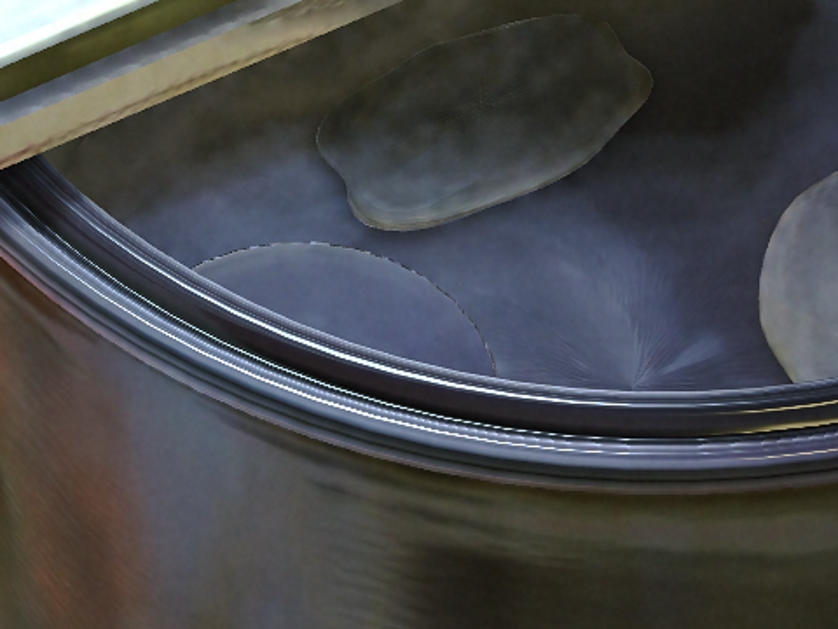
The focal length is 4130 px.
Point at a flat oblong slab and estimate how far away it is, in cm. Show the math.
Pixel: (470, 116)
Edges: (337, 172), (636, 61)
Size in the image = sqrt((636 - 337)**2 + (172 - 61)**2) = 319 px
True size ~ 12.5 cm
Distance from the camera = focal length * true size / size in the image = 4130 * 12.5 / 319 = 161.8 cm
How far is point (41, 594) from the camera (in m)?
1.285
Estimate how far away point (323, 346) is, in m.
1.096
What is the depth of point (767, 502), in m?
1.089
